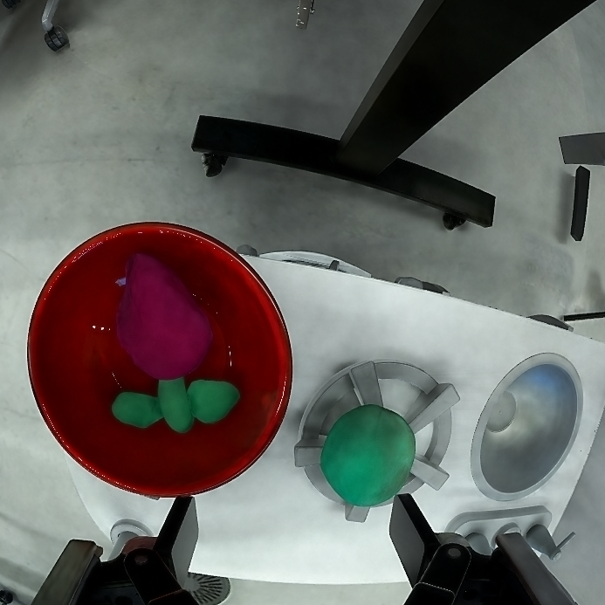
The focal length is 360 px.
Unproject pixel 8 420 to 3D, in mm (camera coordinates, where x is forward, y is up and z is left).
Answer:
(629, -266, 729)

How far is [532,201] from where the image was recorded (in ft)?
2.46

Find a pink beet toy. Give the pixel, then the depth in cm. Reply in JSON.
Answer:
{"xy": [174, 352], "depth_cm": 18.4}

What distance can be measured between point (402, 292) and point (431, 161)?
1.908 ft

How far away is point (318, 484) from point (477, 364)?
0.17 meters

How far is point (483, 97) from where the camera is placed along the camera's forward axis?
0.72 meters

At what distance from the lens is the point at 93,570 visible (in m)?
0.07

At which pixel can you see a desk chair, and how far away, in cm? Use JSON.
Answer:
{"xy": [59, 40], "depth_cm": 56.4}

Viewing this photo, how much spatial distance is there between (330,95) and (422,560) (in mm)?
799

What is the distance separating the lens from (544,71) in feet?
2.45

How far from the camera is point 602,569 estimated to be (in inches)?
8.51

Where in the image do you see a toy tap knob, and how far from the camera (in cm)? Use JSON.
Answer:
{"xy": [539, 543], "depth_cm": 26.5}

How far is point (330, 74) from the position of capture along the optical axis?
26.88 inches

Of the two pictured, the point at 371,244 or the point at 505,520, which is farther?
the point at 371,244

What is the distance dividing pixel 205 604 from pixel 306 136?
46.30 inches

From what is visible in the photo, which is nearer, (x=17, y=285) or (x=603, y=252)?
(x=17, y=285)

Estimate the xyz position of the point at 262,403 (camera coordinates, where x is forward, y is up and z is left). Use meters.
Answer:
(0.200, -0.059, 0.023)

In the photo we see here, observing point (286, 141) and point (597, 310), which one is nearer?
point (286, 141)

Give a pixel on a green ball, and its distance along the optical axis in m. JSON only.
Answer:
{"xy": [379, 453], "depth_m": 0.189}

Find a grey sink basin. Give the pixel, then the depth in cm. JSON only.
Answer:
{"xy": [529, 457], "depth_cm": 33.5}

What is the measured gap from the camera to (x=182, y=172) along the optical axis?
2.165 ft

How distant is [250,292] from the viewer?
189 millimetres
